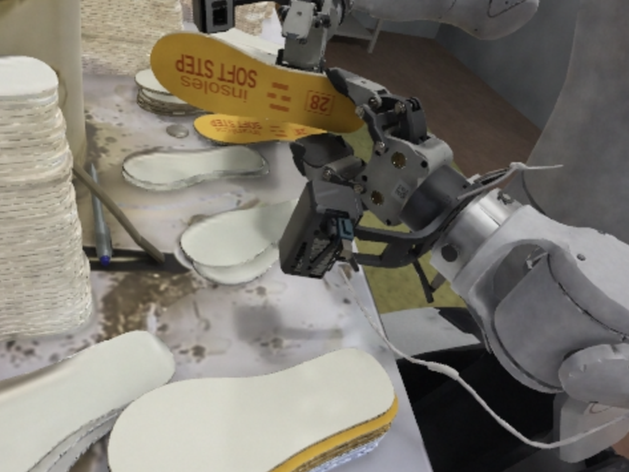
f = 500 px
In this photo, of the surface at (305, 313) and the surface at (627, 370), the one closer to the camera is the surface at (627, 370).
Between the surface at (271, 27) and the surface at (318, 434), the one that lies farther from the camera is the surface at (271, 27).
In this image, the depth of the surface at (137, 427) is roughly 12 in.
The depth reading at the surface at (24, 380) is 13 in.
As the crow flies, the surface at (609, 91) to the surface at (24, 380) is 20 in.
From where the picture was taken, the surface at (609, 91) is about 17 in away.
